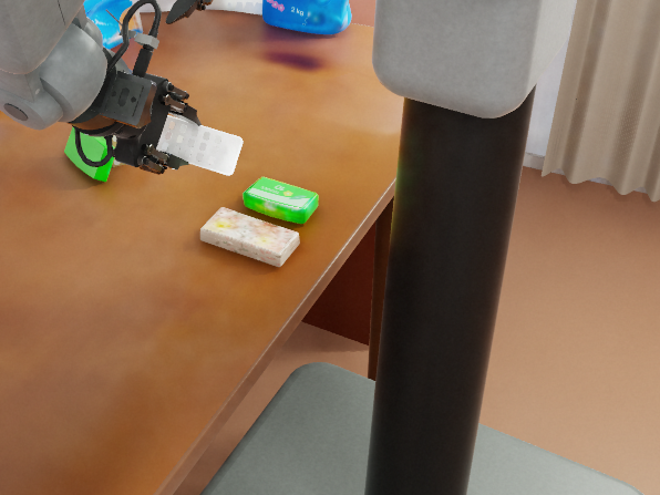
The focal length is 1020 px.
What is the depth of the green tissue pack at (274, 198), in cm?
123.5
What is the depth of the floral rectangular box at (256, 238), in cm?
118.8
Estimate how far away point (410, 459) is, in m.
1.220
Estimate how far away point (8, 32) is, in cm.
70.0
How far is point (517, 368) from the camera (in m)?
2.057
